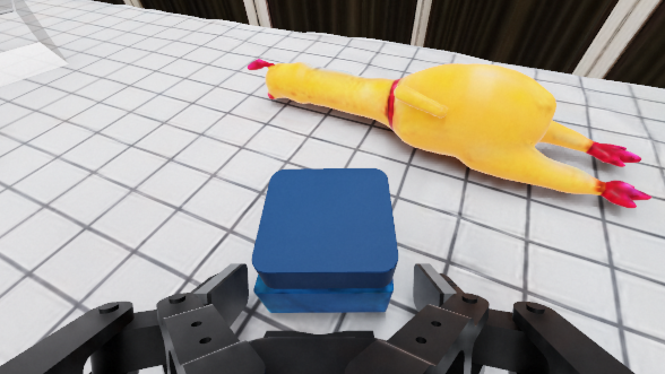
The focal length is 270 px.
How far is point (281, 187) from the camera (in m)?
0.14
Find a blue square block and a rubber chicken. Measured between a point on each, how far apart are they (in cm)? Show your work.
Blue square block: at (343, 210), depth: about 13.1 cm
Rubber chicken: at (456, 113), depth: about 18.3 cm
Offset across the image: about 10.1 cm
Depth offset = 18.3 - 13.1 = 5.2 cm
Total distance = sqrt(offset across the image^2 + depth offset^2) = sqrt(10.1^2 + 5.2^2) = 11.4 cm
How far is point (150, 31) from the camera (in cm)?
41.5
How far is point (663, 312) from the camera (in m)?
0.15
